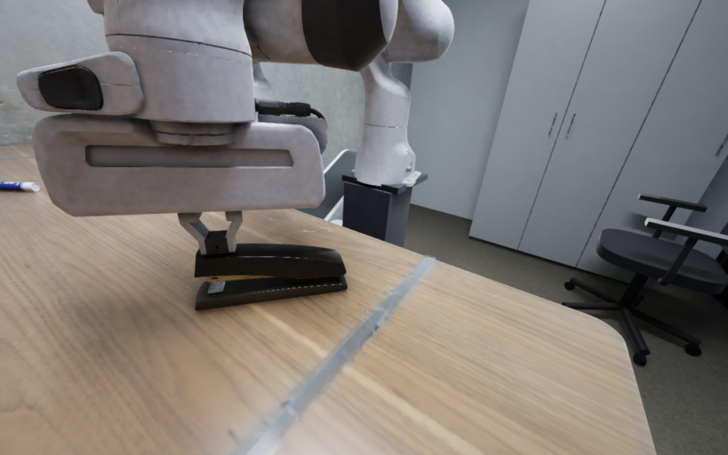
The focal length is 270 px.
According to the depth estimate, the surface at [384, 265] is 371 millimetres from the camera.
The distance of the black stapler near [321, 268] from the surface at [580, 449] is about 244 millimetres.
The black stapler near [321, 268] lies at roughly 295 millimetres from the camera.
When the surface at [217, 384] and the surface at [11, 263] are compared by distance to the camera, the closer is the surface at [217, 384].
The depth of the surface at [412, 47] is 573 millimetres.
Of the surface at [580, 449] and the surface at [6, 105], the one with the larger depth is the surface at [6, 105].
